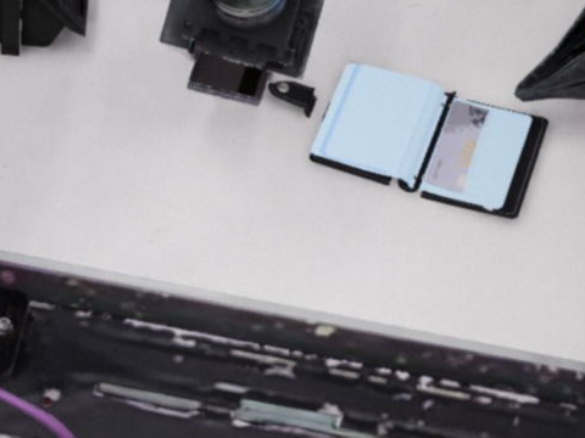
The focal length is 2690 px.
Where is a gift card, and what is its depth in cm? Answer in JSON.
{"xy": [461, 119], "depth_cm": 202.7}
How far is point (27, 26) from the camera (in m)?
2.02
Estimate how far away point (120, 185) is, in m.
1.97
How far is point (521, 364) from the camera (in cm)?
191.6
